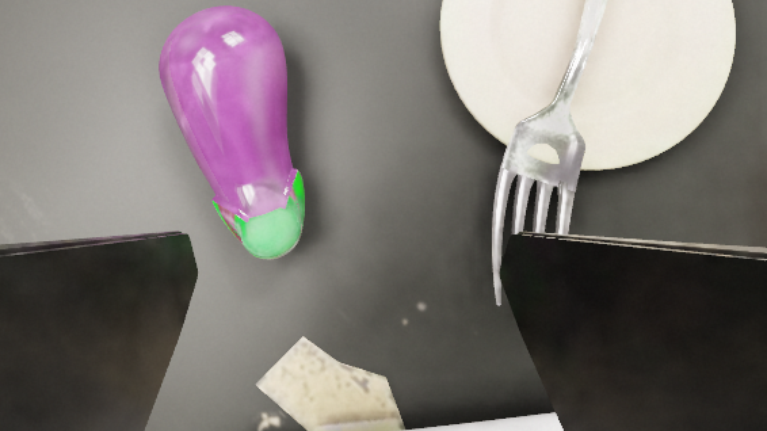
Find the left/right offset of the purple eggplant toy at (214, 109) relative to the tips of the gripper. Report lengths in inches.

Probably 1.4 in left.

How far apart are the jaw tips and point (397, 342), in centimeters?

About 8.0 cm.

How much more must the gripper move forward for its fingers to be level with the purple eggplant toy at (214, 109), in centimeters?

The purple eggplant toy at (214, 109): 5.1 cm.

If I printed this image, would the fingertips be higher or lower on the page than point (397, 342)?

The fingertips are higher in the image.

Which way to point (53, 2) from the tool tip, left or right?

Left, as far as I can tell.

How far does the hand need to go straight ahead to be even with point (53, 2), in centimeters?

Still 11.0 cm.

